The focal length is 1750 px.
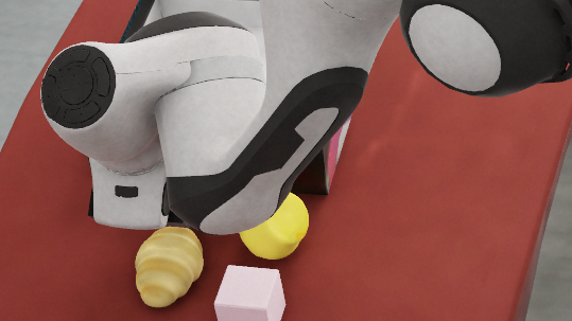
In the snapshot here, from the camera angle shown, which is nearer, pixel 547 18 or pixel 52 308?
pixel 547 18

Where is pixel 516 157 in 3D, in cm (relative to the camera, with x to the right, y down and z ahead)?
(23.1, -0.3, 175.2)

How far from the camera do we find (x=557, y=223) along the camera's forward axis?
2.717m

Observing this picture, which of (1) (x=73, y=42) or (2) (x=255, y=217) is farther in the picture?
(1) (x=73, y=42)

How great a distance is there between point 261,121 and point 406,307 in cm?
37.2

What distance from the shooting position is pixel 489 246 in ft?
5.477

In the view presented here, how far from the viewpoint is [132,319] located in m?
1.663

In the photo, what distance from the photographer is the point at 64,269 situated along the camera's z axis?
67.85 inches

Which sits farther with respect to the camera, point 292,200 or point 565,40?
point 292,200

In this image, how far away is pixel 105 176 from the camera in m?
1.539

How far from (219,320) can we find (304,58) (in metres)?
0.420

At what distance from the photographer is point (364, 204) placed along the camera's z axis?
1.732 m

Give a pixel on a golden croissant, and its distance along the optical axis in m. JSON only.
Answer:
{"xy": [159, 285], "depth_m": 1.658}

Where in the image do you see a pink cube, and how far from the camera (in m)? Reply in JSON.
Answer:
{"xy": [246, 298], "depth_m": 1.596}

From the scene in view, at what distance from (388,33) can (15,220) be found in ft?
1.501

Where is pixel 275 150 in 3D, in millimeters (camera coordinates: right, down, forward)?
(-8, -7, 1332)

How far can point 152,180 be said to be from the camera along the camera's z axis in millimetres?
1527

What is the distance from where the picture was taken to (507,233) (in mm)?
1678

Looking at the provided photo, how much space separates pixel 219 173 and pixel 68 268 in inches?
15.37
